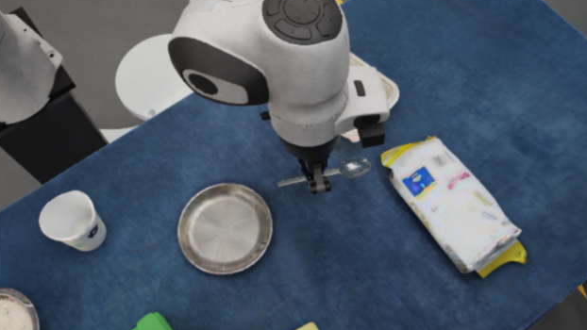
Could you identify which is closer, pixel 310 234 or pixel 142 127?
pixel 310 234

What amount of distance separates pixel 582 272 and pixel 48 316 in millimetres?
743

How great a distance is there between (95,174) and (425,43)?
1.885ft

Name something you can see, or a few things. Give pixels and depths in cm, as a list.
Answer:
- clear plastic spoon (344,169): 82.7 cm
- white paper cup (61,212): 83.7 cm
- metal plate (210,225): 86.7 cm

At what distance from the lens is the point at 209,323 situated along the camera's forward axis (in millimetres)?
808

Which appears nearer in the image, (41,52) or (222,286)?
(222,286)

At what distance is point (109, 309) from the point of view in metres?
0.823

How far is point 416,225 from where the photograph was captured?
2.795 feet

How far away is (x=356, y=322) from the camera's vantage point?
79.8 cm

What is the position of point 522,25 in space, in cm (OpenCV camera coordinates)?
(38.5, -23.4, 99.1)

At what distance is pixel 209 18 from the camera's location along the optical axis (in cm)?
54.9

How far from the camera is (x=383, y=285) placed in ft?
2.684

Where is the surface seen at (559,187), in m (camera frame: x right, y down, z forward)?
(0.391, 0.033, 0.866)

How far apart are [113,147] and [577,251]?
705mm

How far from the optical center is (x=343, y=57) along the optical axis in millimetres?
541

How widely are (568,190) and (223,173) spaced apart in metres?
0.513

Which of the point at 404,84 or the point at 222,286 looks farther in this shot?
the point at 404,84

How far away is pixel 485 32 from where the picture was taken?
98.9 centimetres
